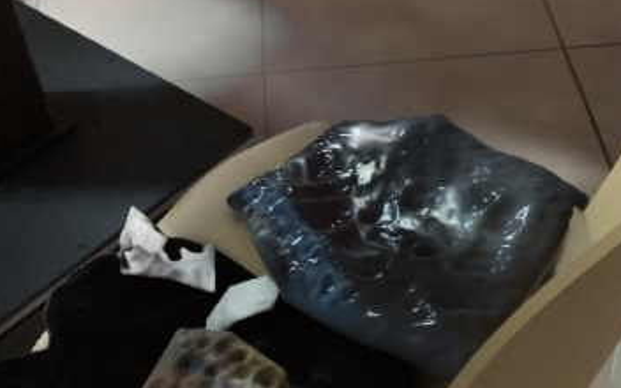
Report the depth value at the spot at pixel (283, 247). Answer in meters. 0.877
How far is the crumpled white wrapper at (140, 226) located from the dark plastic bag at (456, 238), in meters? 0.294
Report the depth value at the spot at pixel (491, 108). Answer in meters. 1.748
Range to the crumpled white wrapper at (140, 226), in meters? 0.957
